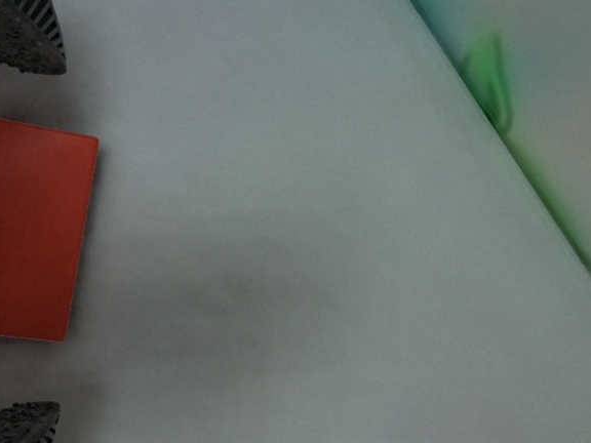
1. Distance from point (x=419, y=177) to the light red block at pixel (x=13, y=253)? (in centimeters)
roughly 13.8 cm
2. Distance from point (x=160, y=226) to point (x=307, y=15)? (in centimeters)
roughly 8.8 cm
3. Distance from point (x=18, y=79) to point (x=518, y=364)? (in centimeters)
roughly 20.0 cm
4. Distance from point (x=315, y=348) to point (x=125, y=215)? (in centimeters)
roughly 7.7 cm
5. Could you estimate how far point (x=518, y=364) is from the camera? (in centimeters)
roughly 28.4 cm
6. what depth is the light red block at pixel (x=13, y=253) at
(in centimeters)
roughly 21.8 cm
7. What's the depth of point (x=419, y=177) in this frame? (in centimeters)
roughly 27.4 cm
